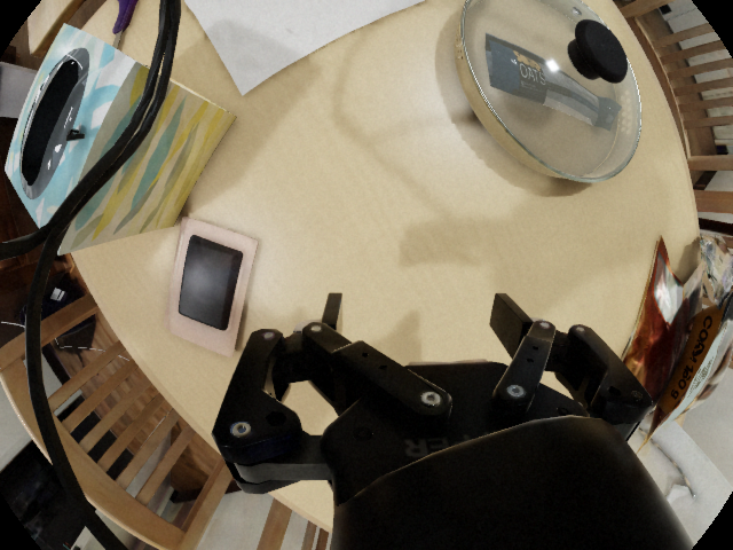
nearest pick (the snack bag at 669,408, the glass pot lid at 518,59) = glass pot lid
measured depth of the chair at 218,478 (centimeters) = 42.6
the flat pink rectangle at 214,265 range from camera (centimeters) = 21.8
